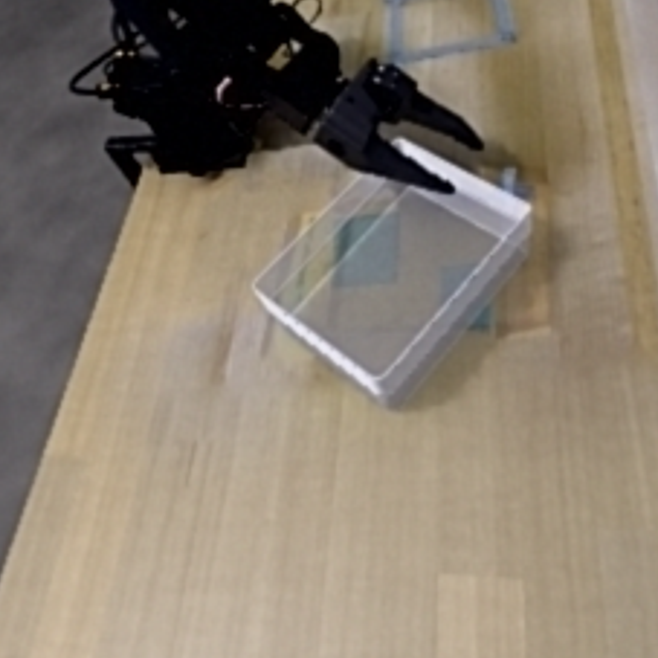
**Could you estimate how far the translucent plastic bin near 404,276 is from the camera?**
About 57.6 centimeters

**Report the depth value at the point at 253,459.**
About 54.8 centimeters

**Who is nearer to the camera, the point at 24,357 or the point at 592,439?**
The point at 592,439

**which one closer to camera, the point at 163,39 or the point at 160,82?**
The point at 163,39

**How far is the point at 15,514 from where the picture was taken?**
About 154.0 centimeters

**depth of the point at 598,201**
About 56.1 centimeters

**What's the spatial distance between the point at 253,459 and the translucent plastic bin near 404,276?**
About 15.7 centimeters

